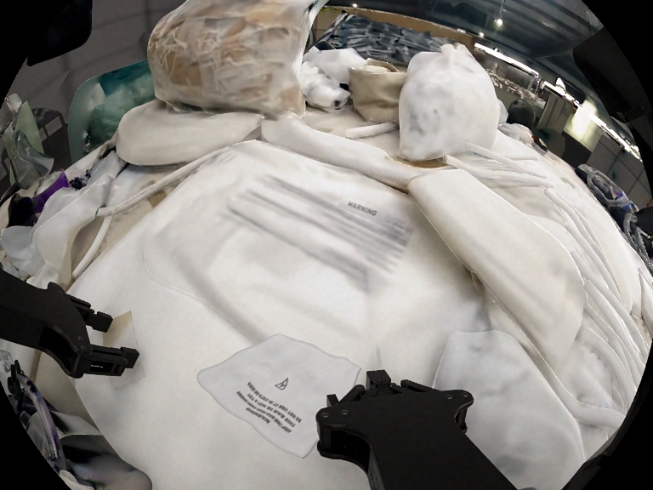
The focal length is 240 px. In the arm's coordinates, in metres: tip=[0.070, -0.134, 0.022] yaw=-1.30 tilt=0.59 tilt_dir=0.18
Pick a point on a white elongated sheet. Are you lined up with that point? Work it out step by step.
White elongated sheet: at (518, 246)
Going straight down, the gripper lands at: (371, 379)
Error right in the picture ≈ 0.179 m
Error up in the picture ≈ 0.105 m
Picture right, in the arm's axes = (cos(yaw), sin(yaw)) = (cos(-1.30), sin(-1.30)) = (0.267, -0.964)
Picture up, in the arm's axes = (-sin(yaw), cos(yaw)) = (0.964, 0.267)
Move = error right × picture right + error up × picture up = 0.179 × (0.267, -0.964) + 0.105 × (0.964, 0.267) = (0.149, -0.145) m
Goal = tip + move = (0.070, -0.134) + (0.149, -0.145) = (0.219, -0.279) m
Length of the move = √(0.149² + (-0.145)²) = 0.208 m
Lined up (within 0.02 m)? 0.208 ≥ 0.02, so no
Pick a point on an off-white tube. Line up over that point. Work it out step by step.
Off-white tube: at (573, 230)
Going straight down, the gripper lands at: (371, 379)
Error right in the picture ≈ 0.386 m
Error up in the picture ≈ 0.150 m
Picture right, in the arm's axes = (cos(yaw), sin(yaw)) = (cos(-1.30), sin(-1.30)) = (0.267, -0.964)
Picture up, in the arm's axes = (-sin(yaw), cos(yaw)) = (0.964, 0.267)
Move = error right × picture right + error up × picture up = 0.386 × (0.267, -0.964) + 0.150 × (0.964, 0.267) = (0.248, -0.332) m
Goal = tip + move = (0.070, -0.134) + (0.248, -0.332) = (0.318, -0.466) m
Length of the move = √(0.248² + (-0.332)²) = 0.414 m
Already lined up (within 0.02 m)? 0.414 ≥ 0.02, so no
